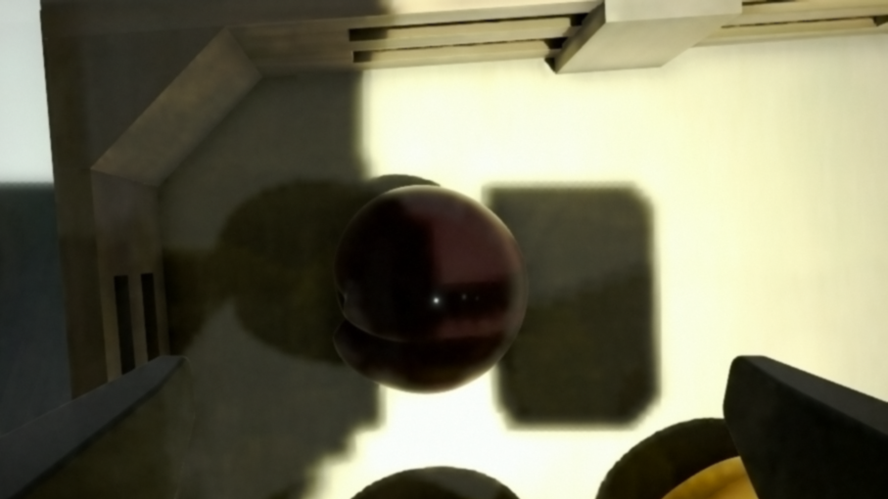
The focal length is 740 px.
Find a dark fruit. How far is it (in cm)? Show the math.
Position in the image: (438, 293)
Edge pixels: (430, 185), (430, 394)
Apparent size = 394 - 185 = 209 px
Physical size ~ 5.0 cm
Depth = focal length * physical size / apparent size = 740 * 5.0 / 209 = 17.7 cm
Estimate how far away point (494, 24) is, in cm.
18.2
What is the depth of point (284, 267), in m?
0.214
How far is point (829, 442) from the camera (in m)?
0.088
